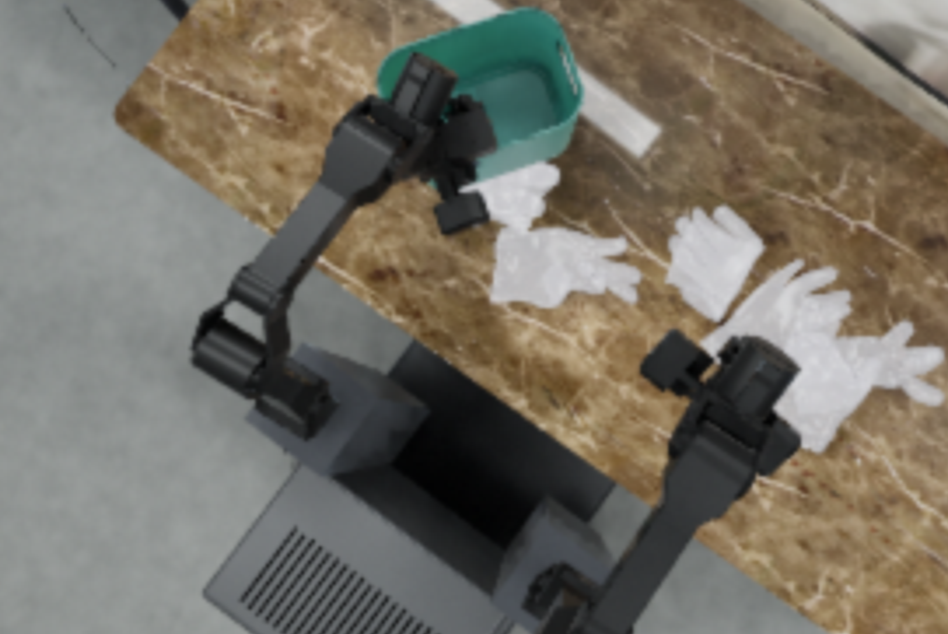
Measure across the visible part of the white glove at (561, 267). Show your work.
True span ~ 20.4 cm
Edges: (497, 267), (636, 267)
Apparent span = 636 - 497 = 139 px
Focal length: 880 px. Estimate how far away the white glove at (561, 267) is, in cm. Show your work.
Depth = focal length * true span / apparent span = 880 * 20.4 / 139 = 129.2 cm
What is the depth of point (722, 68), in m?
1.325
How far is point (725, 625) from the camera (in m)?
1.986
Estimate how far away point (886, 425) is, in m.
1.287
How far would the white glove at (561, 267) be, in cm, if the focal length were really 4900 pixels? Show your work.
Depth = focal length * true span / apparent span = 4900 * 20.4 / 139 = 719.1 cm
